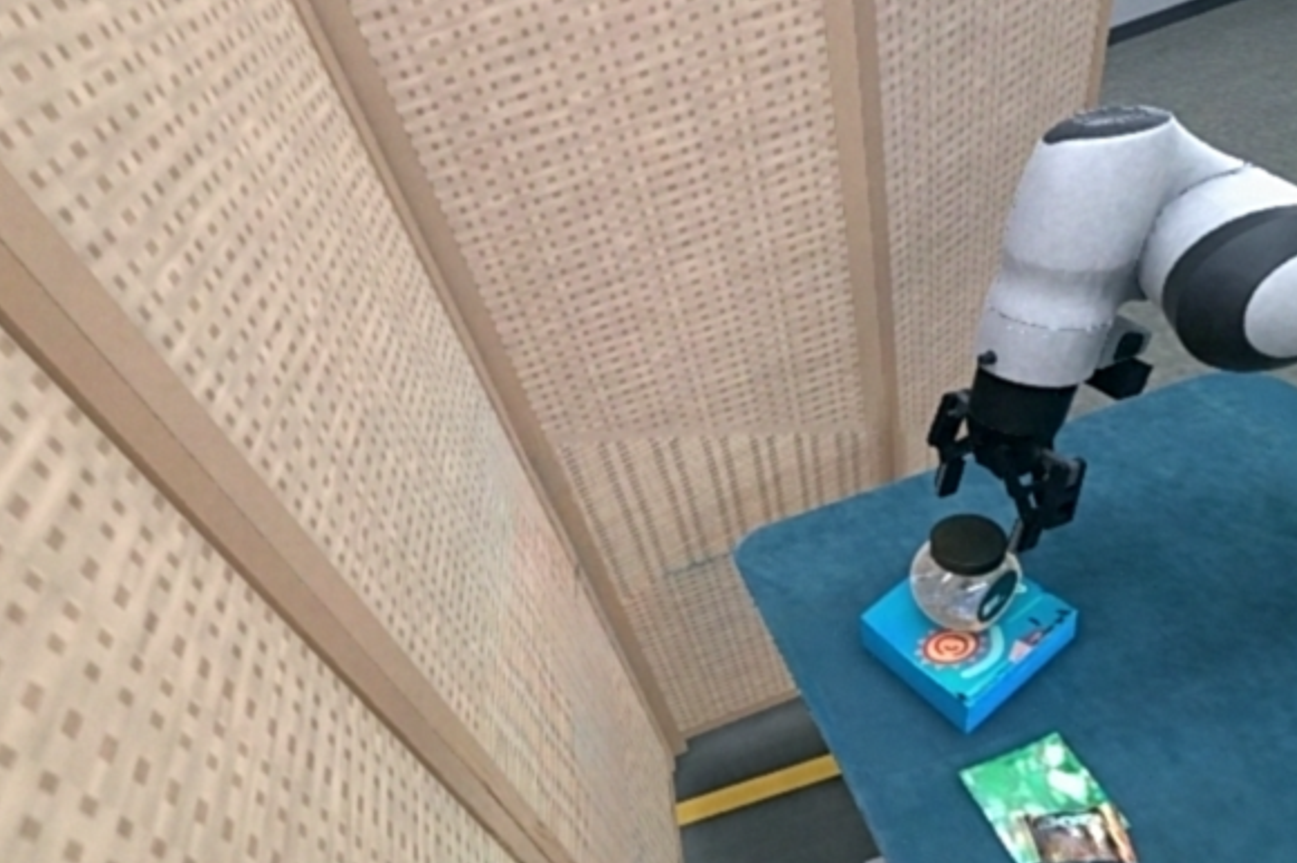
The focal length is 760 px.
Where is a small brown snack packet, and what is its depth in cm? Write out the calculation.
Location: (1054, 835)
Opposite edges: (1035, 846), (1124, 832)
Apparent size = √((1124 − 1035)² + (846 − 832)²) = 90 px
Real size ≈ 7.3 cm
Distance from the camera = focal length × real size ÷ apparent size = 760 × 7.3 ÷ 90 = 61.6 cm
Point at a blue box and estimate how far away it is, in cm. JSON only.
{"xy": [1025, 633], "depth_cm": 73.7}
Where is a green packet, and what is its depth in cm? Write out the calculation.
Location: (1054, 765)
Opposite edges: (992, 822), (1075, 760)
Apparent size = √((1075 − 992)² + (822 − 760)²) = 104 px
Real size ≈ 9.7 cm
Distance from the camera = focal length × real size ÷ apparent size = 760 × 9.7 ÷ 104 = 70.9 cm
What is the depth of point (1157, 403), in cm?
97.3
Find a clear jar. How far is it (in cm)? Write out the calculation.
Location: (976, 595)
Opposite edges: (910, 581), (1012, 595)
Apparent size = √((1012 − 910)² + (595 − 581)²) = 103 px
Real size ≈ 9.7 cm
Distance from the camera = focal length × real size ÷ apparent size = 760 × 9.7 ÷ 103 = 71.6 cm
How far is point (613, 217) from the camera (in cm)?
85.7
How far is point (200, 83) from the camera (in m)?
0.48
